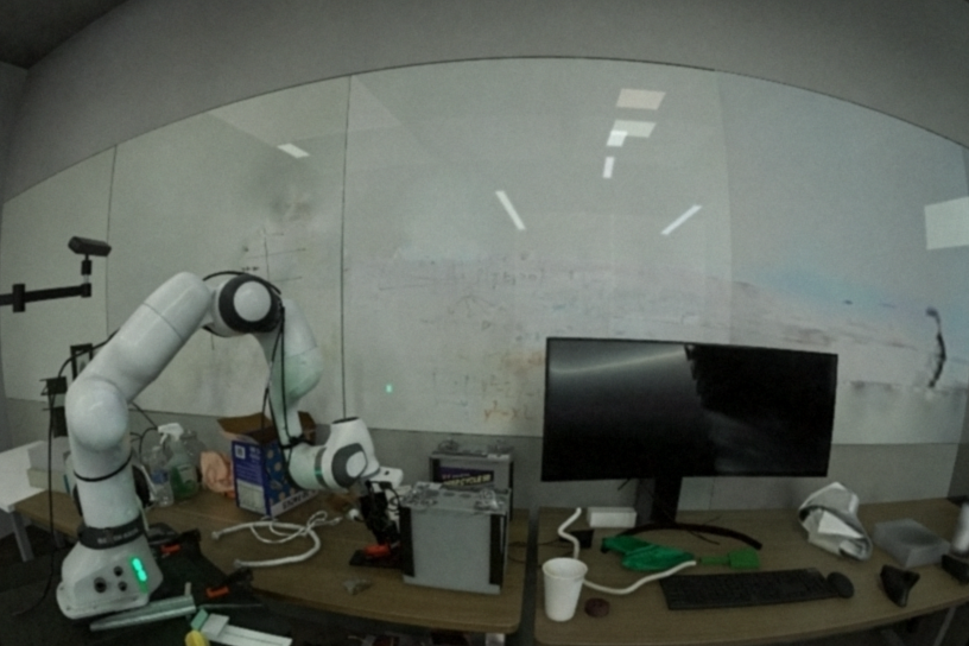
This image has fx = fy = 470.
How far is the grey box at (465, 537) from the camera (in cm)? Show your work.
Physical size ≈ 23.5 cm
Opposite edges: (399, 533), (508, 541)
Size in the image = √((508 − 399)² + (541 − 533)²) = 109 px
Depth = focal length × physical size / size in the image = 470 × 23.5 / 109 = 101.3 cm
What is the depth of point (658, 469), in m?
1.143
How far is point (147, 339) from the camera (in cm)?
64.8
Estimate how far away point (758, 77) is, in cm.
109.2
